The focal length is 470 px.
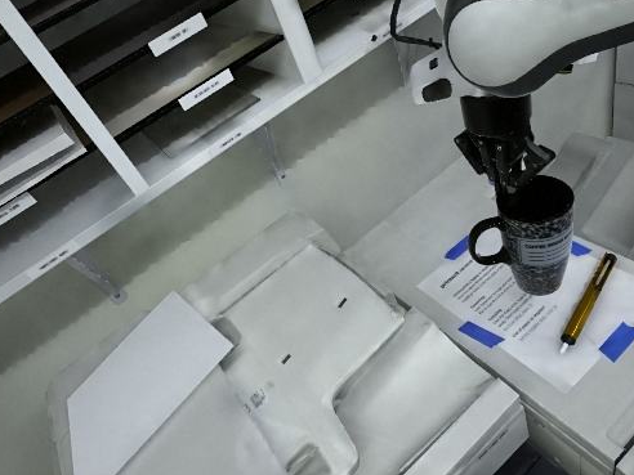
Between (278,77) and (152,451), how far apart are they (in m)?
0.514

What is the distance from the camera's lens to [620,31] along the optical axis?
28.5cm

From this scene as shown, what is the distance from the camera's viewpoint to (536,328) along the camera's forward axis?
2.287 feet

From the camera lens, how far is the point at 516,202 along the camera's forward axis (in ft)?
2.084

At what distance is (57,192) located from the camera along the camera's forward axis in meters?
0.643

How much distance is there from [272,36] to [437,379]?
0.498 m

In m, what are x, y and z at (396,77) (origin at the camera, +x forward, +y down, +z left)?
(1.082, -0.369, -0.183)

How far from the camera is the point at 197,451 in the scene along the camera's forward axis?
1.899 feet

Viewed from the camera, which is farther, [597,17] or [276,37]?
[276,37]

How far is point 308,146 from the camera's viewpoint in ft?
3.375

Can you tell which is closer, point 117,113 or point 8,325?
point 117,113

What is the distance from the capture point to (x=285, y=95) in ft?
1.974

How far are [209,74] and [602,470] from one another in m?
0.683

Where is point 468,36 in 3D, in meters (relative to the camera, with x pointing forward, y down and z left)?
(0.343, -0.147, -0.111)

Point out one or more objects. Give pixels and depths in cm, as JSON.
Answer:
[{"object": "black patterned mug", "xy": [539, 210], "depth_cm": 64.1}, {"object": "paper sheet", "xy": [102, 402], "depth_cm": 68.4}, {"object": "office machine", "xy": [318, 353], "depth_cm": 64.6}, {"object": "golden-yellow rod", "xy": [608, 260], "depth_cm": 71.8}]

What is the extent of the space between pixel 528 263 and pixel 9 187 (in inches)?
24.05

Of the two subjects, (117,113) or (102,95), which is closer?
(117,113)

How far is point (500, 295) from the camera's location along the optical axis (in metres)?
0.756
